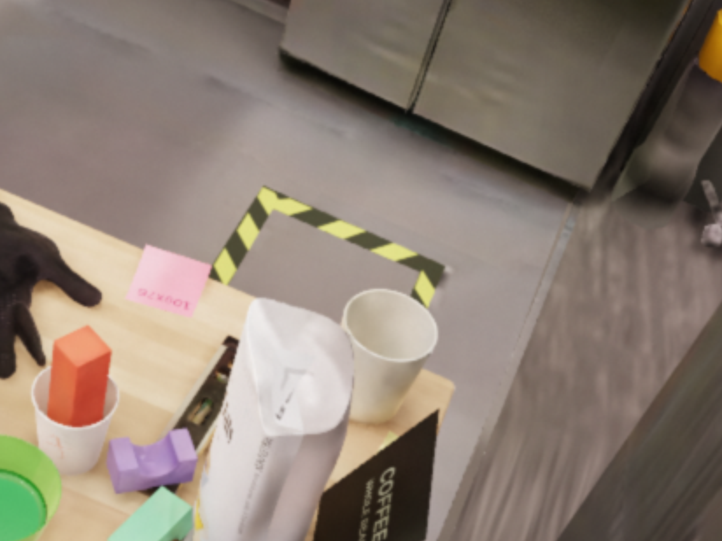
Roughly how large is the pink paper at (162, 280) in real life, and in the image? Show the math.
Physical span: about 7.4 cm
Endpoints: (136, 271), (201, 293)
Span in the image = sqrt((201 - 136)^2 + (293 - 271)^2) = 69 px
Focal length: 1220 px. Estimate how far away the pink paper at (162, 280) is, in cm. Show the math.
Distance = focal length * physical span / span in the image = 1220 * 7.4 / 69 = 130.8 cm
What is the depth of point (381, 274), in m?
2.97
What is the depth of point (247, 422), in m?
0.95
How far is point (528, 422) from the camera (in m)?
2.80
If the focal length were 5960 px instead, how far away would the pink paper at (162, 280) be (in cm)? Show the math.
Distance = focal length * physical span / span in the image = 5960 * 7.4 / 69 = 639.2 cm
